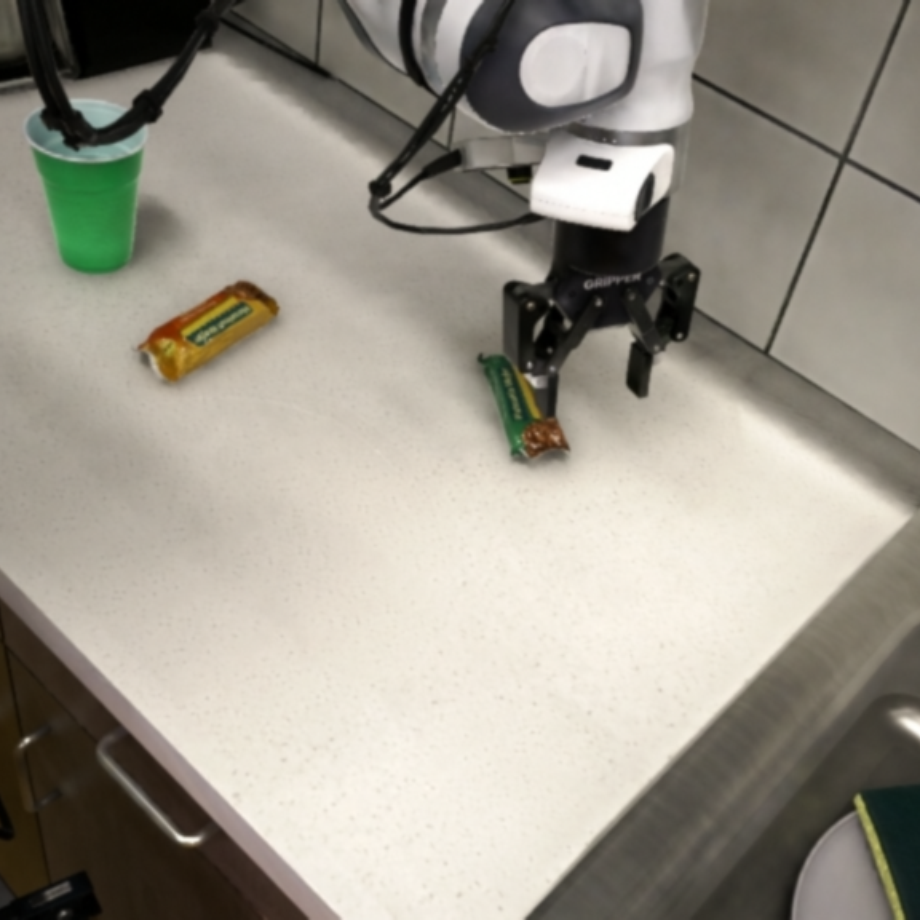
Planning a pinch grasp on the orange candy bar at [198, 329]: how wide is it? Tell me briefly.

About 4.2 cm.

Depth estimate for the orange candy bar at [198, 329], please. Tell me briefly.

I'd say 93.9 cm.

